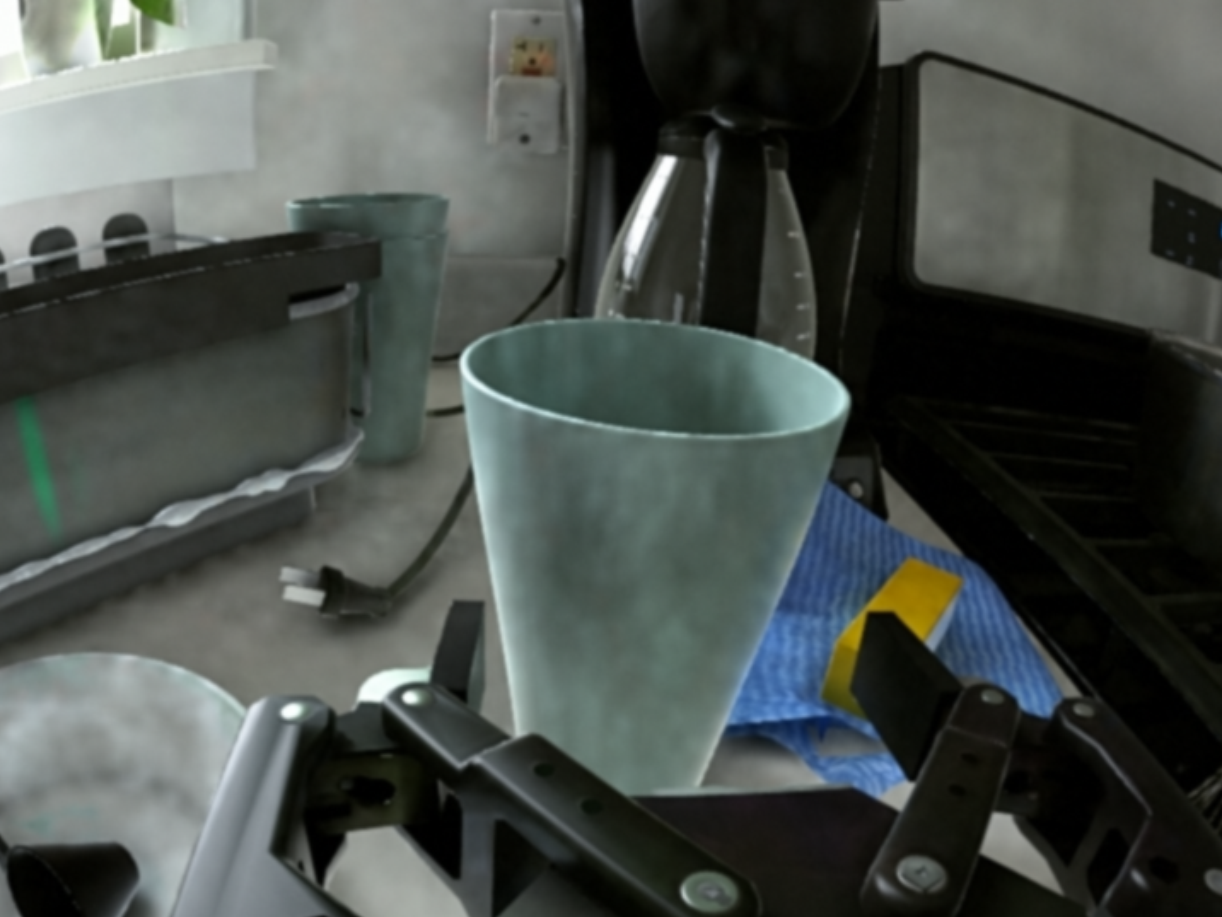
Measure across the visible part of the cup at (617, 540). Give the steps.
Real size ≈ 7.2 cm
Endpoints: (476, 489), (778, 599)
Size in the image = √((778 - 476)² + (599 - 489)²) = 321 px
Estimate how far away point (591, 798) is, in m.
0.085
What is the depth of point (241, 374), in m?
0.273
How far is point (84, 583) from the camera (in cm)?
27.4
